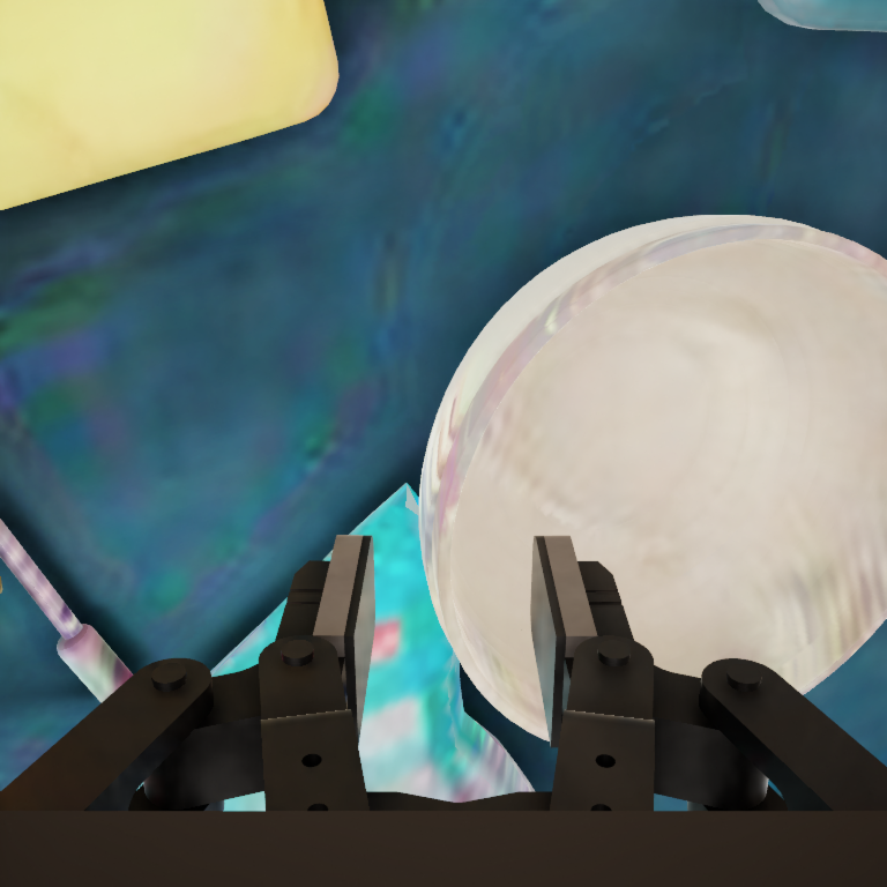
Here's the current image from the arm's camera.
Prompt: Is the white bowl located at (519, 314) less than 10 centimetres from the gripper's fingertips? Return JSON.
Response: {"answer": true}

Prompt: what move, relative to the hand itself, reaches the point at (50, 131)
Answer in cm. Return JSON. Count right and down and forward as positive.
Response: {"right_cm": -7.3, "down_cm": -8.2, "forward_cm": 2.4}

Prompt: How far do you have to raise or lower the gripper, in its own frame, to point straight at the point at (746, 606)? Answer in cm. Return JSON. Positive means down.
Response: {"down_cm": 4.0}

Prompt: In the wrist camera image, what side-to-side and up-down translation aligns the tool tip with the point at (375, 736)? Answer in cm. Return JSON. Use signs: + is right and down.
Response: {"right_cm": -1.9, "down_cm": 6.9}

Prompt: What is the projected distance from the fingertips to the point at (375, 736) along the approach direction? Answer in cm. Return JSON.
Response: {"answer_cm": 4.5}

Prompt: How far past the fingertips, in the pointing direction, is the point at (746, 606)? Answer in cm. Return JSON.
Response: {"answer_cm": 5.9}

